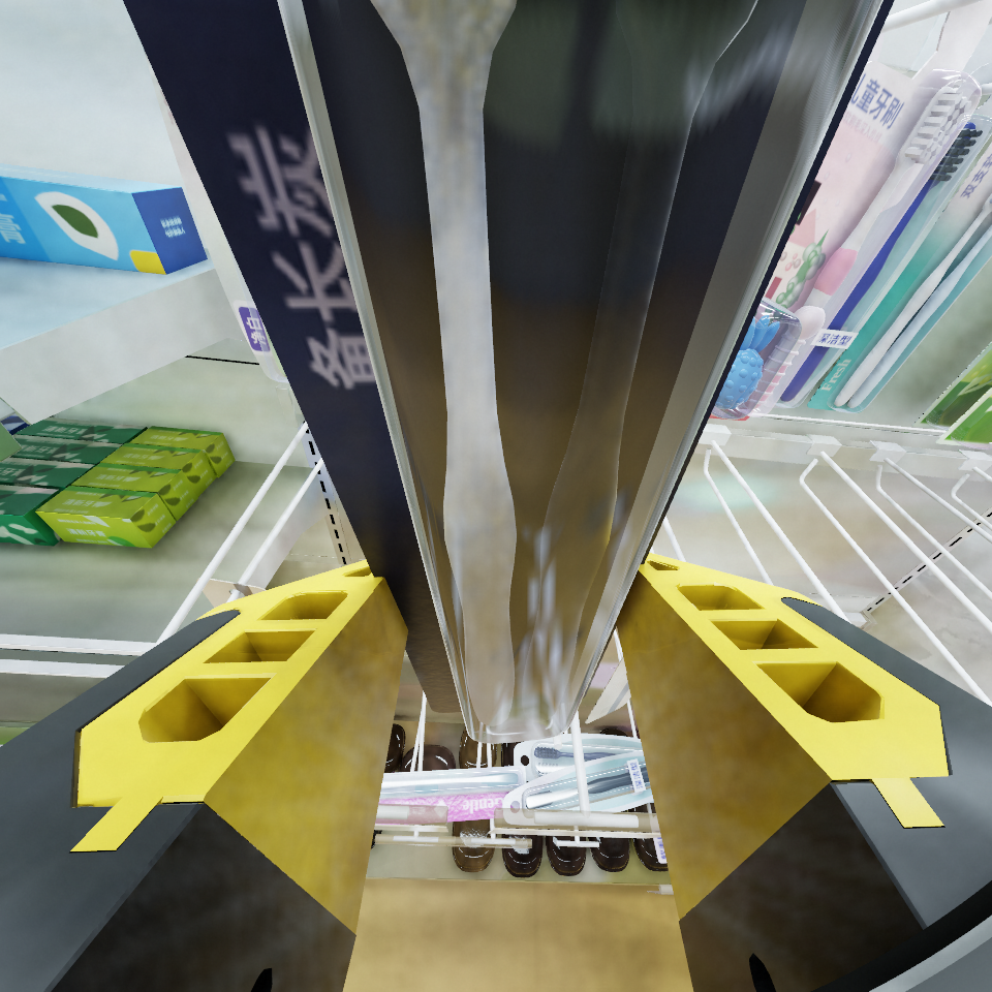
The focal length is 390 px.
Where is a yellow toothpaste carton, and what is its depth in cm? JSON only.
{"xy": [79, 522], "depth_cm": 34.7}
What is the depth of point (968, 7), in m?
0.14
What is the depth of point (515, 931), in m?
0.86
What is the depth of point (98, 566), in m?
0.35
